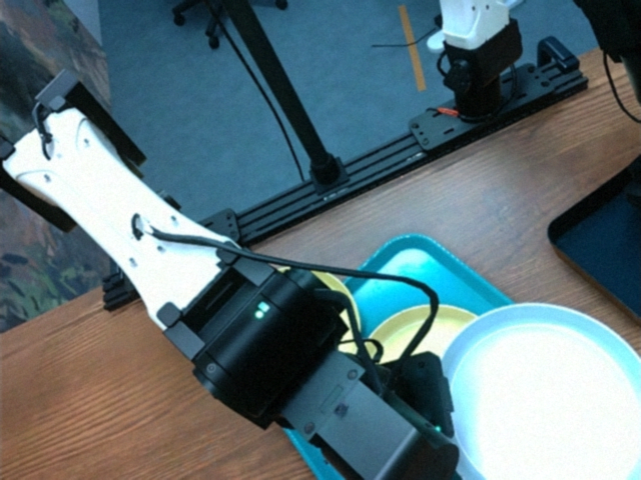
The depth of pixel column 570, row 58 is 0.728 meters.
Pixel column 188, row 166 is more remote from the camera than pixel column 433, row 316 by 1.754 meters.
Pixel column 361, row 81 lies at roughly 1.973 meters from the camera.
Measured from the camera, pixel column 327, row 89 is 2.015 meters away.
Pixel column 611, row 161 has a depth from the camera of 0.664 meters.
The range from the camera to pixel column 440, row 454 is 0.271 meters.
